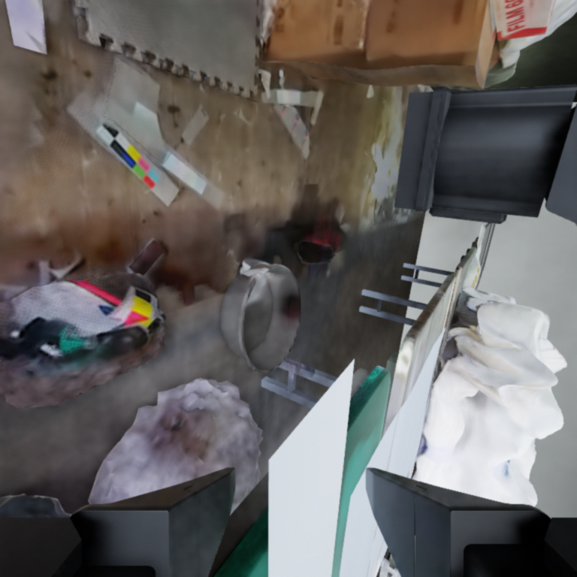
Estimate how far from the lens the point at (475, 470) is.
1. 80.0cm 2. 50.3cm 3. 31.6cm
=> 1.
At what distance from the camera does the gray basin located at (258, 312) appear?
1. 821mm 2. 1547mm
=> 2.
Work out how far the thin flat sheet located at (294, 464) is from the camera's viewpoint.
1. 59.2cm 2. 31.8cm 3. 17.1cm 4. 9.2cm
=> 3.
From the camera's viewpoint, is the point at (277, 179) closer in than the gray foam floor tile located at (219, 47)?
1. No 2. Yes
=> 1.
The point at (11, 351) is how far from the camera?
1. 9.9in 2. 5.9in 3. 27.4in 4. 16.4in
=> 3.
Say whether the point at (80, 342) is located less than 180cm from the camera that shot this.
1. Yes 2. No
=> 1.
